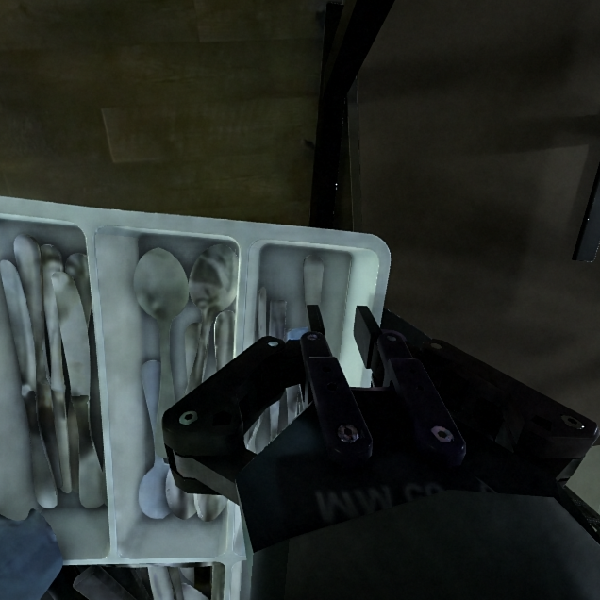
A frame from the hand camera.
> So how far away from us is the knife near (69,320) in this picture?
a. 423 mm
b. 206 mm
b
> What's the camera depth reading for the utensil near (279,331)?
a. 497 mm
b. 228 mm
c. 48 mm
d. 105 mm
b
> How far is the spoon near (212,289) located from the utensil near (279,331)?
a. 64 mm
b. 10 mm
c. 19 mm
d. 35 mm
a
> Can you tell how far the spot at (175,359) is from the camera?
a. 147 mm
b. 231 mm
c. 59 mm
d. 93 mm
b
